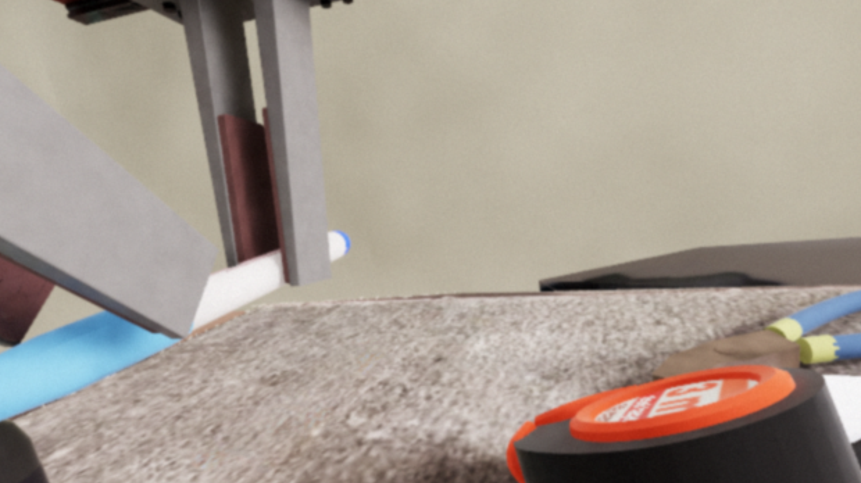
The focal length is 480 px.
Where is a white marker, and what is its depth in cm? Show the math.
Position in the image: (10, 372)
Opposite edges: (35, 337), (59, 398)
Span in the image = √((59 − 35)² + (398 − 337)²) = 66 px
Actual span ≈ 1.2 cm
Depth = focal length × actual span / span in the image = 480 × 1.2 / 66 = 8.7 cm
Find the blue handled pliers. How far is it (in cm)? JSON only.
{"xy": [715, 354], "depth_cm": 22.5}
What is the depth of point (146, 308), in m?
0.083
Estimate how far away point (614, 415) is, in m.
0.122
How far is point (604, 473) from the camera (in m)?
0.097
